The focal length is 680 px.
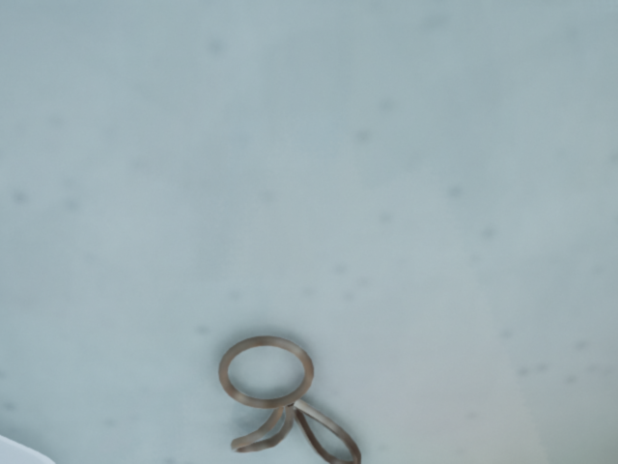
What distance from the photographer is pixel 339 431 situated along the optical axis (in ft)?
0.495

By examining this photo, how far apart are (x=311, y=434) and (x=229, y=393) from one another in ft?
0.072

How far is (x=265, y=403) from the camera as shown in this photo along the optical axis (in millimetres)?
146

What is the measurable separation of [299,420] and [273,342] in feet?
0.076

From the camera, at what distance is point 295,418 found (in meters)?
0.148

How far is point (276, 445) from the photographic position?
153mm

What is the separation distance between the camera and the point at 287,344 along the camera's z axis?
137mm

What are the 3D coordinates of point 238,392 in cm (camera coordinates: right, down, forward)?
(-1.5, 3.4, 14.4)

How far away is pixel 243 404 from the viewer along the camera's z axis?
14.5 centimetres

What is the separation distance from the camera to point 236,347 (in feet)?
0.449

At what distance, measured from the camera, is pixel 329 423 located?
0.150 metres

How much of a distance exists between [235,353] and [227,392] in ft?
0.038

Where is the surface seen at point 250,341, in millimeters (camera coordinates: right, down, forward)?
(-12, 22, 136)

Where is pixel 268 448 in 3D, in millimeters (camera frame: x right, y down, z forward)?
(-9, 48, 152)

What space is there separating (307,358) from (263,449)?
0.092 feet

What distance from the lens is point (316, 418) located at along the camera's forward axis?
14.8cm
